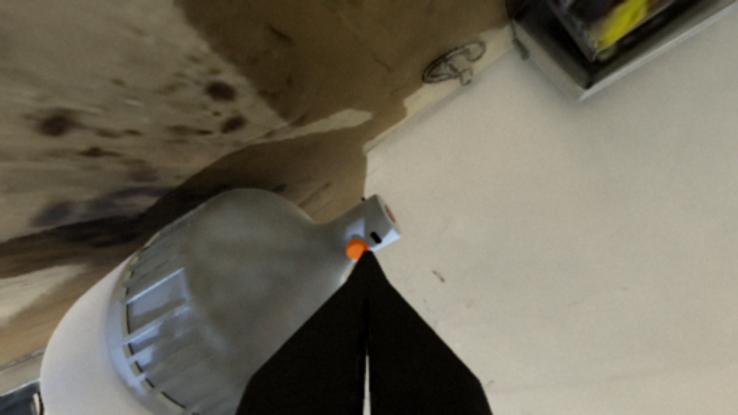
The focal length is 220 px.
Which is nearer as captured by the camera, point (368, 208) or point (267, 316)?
point (267, 316)

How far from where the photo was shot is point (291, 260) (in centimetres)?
11.4

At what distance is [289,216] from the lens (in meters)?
0.136

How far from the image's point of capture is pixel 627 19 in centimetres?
8.4

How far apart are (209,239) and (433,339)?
0.099m

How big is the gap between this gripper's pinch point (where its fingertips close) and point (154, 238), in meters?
0.115

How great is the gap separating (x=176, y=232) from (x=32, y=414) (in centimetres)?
45.8

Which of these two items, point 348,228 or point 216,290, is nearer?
point 216,290

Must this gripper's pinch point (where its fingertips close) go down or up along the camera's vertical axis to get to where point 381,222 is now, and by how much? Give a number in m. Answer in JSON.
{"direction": "up", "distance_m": 0.019}

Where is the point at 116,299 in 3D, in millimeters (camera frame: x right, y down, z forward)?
(-112, 40, 99)

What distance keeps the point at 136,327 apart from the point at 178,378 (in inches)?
1.09

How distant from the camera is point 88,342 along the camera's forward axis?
0.101m

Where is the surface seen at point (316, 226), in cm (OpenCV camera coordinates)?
(-3.1, 1.1, 13.1)

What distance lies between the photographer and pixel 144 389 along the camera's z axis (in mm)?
90

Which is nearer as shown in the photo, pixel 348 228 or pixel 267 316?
pixel 267 316

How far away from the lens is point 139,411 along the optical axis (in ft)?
0.317

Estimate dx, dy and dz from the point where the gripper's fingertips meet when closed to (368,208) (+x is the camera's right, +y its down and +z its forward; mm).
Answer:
(0, -26, 4)

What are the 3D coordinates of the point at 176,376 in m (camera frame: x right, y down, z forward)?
(-0.076, 0.067, 0.088)

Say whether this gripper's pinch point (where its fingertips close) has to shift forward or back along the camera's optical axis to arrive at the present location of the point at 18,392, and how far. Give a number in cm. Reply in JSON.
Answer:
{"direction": "forward", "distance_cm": 16.6}

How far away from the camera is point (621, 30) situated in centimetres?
8.7

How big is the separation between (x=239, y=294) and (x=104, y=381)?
7.0cm

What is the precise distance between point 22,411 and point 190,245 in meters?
0.470

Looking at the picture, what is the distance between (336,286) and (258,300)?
0.145 feet

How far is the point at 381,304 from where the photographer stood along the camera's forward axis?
0.210 feet

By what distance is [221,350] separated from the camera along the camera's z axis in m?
0.085
